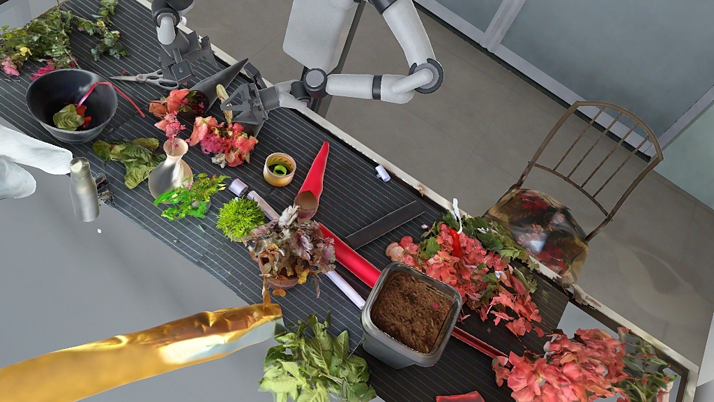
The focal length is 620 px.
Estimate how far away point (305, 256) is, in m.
1.46
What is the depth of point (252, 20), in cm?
334.5
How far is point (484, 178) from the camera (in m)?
3.17
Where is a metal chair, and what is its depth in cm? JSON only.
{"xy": [539, 224], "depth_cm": 241.4}
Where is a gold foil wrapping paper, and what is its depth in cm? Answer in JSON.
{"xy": [127, 352], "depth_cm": 129.7}
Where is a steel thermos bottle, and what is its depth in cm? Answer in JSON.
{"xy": [90, 211], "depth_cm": 152.0}
